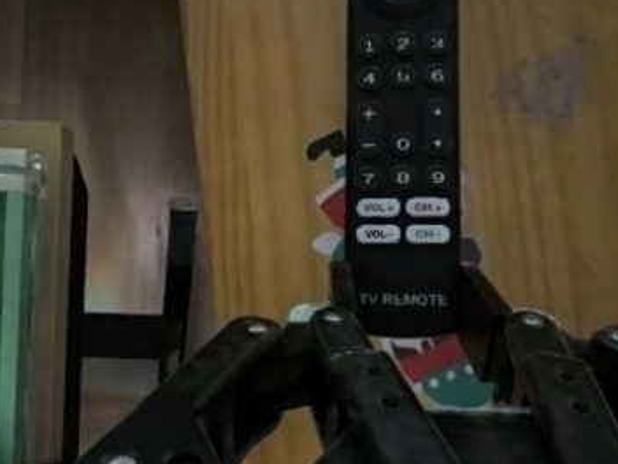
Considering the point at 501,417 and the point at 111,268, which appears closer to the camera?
the point at 501,417

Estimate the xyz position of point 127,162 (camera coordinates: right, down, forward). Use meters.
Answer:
(-0.439, -0.164, 1.238)

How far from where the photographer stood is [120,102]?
49.30 inches

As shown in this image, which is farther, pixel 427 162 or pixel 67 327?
pixel 67 327

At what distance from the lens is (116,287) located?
1.21 meters

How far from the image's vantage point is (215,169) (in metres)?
0.27

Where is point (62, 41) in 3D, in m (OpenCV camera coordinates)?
(-0.599, -0.457, 1.267)

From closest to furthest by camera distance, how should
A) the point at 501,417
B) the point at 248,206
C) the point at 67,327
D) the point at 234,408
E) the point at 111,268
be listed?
the point at 501,417, the point at 234,408, the point at 248,206, the point at 67,327, the point at 111,268

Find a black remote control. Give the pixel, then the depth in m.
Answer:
(413, 13), 0.175 m

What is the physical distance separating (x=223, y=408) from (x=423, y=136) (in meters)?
0.11

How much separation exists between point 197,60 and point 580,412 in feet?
0.81

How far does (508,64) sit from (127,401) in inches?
45.82

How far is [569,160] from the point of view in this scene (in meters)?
0.27

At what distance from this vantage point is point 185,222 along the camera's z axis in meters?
1.09

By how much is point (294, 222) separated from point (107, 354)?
3.263ft

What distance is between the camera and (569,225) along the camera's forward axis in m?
0.27

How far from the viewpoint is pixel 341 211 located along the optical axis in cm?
26.8

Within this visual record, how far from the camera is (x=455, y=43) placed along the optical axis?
0.17 meters
